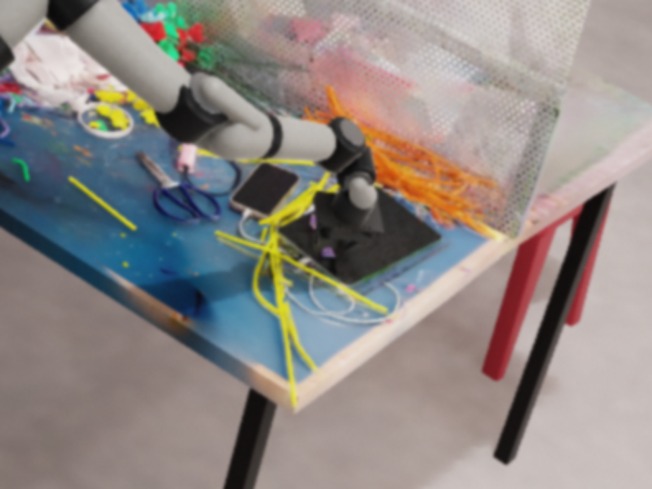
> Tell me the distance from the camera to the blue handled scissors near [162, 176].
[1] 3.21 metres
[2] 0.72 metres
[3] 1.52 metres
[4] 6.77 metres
[1] 3.21 metres
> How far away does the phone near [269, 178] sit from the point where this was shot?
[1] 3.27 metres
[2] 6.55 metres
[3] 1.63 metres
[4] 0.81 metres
[1] 3.27 metres
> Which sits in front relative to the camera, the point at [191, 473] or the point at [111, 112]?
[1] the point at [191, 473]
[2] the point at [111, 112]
[2] the point at [111, 112]
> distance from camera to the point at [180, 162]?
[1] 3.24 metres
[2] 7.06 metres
[1] 3.24 metres
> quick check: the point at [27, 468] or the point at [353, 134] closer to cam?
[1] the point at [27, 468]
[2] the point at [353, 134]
[2] the point at [353, 134]
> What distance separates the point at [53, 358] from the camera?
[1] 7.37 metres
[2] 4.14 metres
[2] 4.14 metres
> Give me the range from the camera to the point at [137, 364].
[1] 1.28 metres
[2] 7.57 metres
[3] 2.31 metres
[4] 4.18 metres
[4] 4.18 metres
